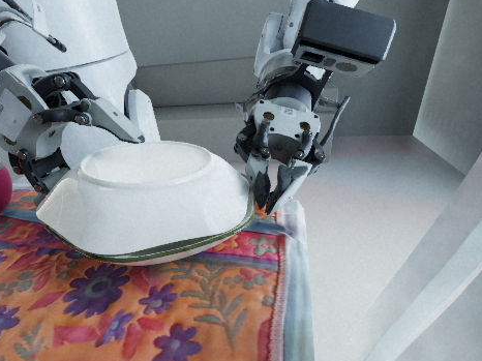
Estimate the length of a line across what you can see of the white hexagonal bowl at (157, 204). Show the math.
Physical span: about 17.7 cm
Edges: (38, 218), (240, 174)
Span in pixels = sqrt((240 - 38)^2 + (218 - 174)^2) = 207 px
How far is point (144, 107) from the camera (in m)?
0.525
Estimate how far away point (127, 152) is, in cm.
27.9
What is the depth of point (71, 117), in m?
0.225
